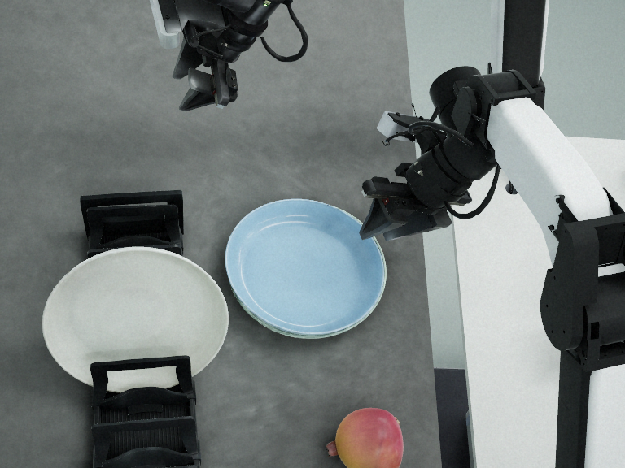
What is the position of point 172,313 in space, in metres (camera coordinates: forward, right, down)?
(1.048, -0.155, 0.088)

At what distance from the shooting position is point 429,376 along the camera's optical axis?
1.130 m

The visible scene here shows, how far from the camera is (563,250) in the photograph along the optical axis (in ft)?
2.542

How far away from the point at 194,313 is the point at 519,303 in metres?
0.421

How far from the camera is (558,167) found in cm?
83.1

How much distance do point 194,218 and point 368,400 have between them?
1.071 ft

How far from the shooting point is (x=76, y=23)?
138.8 centimetres

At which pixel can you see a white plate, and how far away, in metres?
[170,301], 1.039 metres

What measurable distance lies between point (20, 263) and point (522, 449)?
2.104 feet

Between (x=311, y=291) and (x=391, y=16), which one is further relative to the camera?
(x=391, y=16)

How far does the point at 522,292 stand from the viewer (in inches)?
47.64

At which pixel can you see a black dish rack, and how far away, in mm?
(168, 434), 1054 mm

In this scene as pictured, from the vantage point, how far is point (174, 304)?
104.2cm

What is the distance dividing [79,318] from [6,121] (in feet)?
1.254

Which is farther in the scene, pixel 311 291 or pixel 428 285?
pixel 428 285

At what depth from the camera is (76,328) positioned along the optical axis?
103.8 cm

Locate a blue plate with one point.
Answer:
(310, 248)

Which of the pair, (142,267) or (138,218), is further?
(138,218)

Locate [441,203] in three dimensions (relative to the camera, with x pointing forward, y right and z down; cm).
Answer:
(104.8, 14.3, -3.4)

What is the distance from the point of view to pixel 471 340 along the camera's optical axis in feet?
3.826

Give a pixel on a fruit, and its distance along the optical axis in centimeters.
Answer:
[373, 444], 100.1 centimeters
